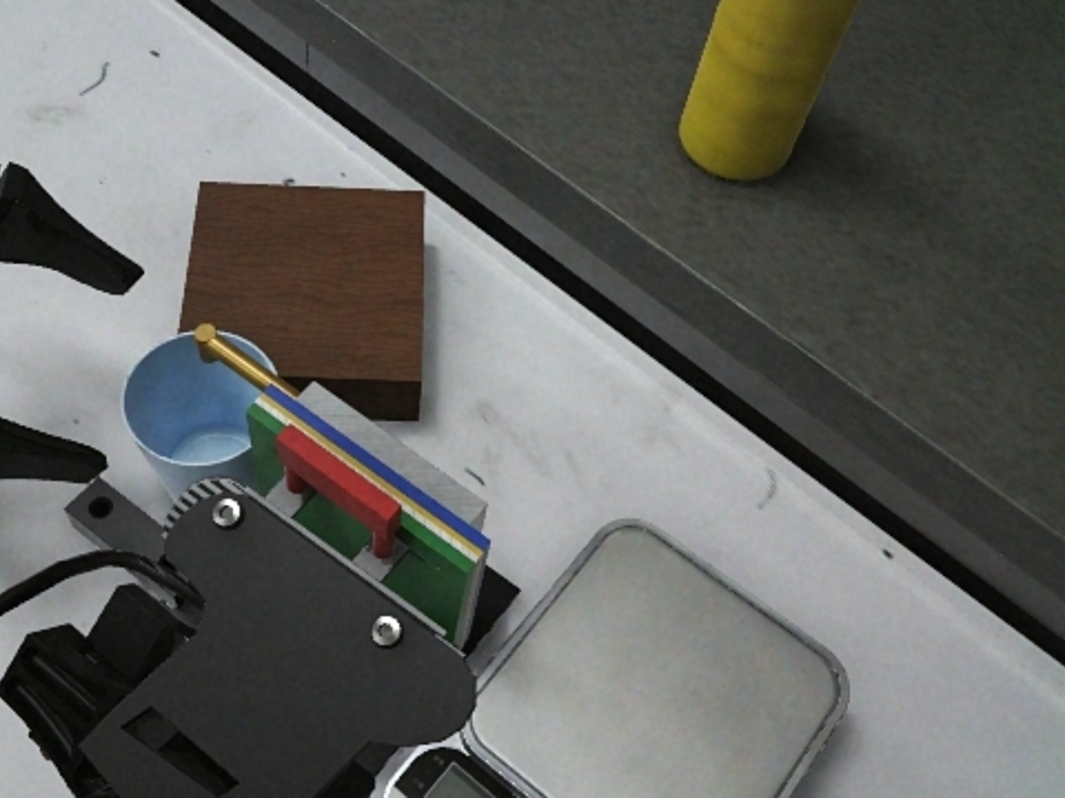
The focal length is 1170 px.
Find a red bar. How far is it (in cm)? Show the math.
Location: (327, 471)
Endpoints: (277, 447), (394, 534)
Size in the image = sqrt((394 - 277)**2 + (534 - 447)**2) = 146 px
Physical size ~ 5.9 cm
Depth = focal length * physical size / size in the image = 1170 * 5.9 / 146 = 47.3 cm
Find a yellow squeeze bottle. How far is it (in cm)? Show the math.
Location: (779, 72)
Endpoints: (703, 50), (814, 100)
Size in the image = sqrt((814 - 703)**2 + (100 - 50)**2) = 122 px
Physical size ~ 6.1 cm
Depth = focal length * physical size / size in the image = 1170 * 6.1 / 122 = 58.5 cm
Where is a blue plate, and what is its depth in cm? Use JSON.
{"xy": [376, 468], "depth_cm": 49.5}
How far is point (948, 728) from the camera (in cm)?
58.4
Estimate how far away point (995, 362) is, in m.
0.58
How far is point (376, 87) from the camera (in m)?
0.70
